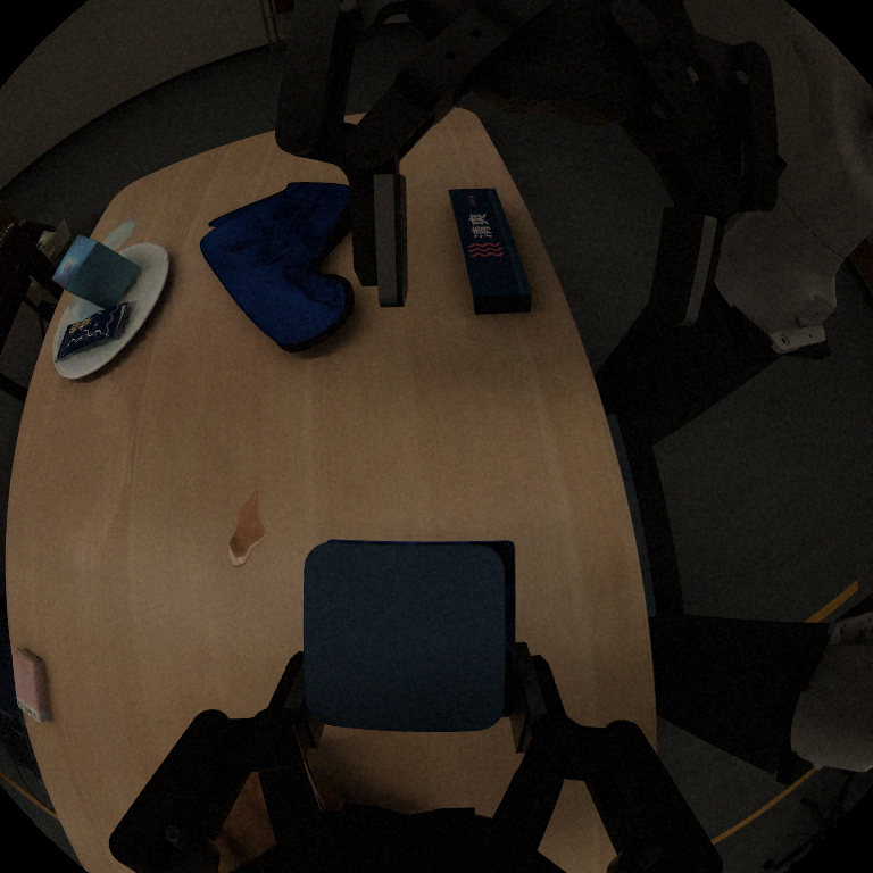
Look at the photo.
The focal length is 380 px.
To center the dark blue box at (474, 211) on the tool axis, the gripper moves 45 millimeters right and 264 millimeters up.
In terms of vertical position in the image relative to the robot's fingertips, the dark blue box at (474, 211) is further up.
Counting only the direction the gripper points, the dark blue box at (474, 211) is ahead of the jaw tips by 276 millimeters.
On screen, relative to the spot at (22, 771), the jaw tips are higher.
